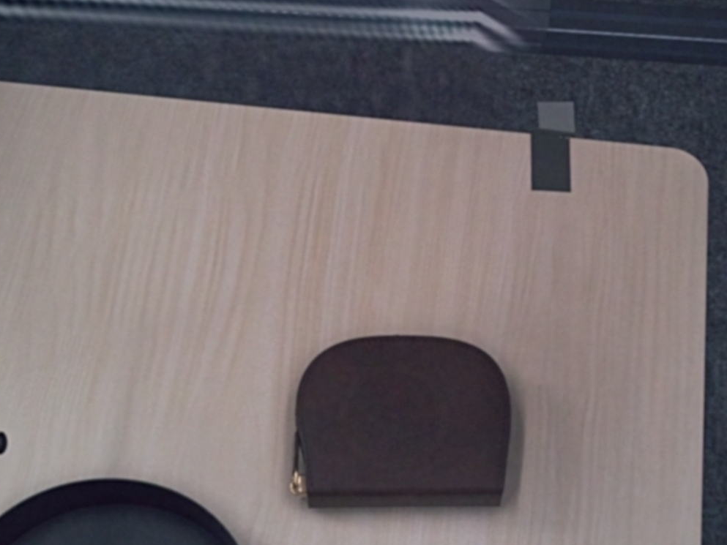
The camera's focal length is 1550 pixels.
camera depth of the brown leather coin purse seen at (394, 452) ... 30.4 in
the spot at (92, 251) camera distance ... 34.1 in
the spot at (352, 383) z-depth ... 31.1 in
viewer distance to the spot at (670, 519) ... 30.8 in
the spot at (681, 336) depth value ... 32.8 in
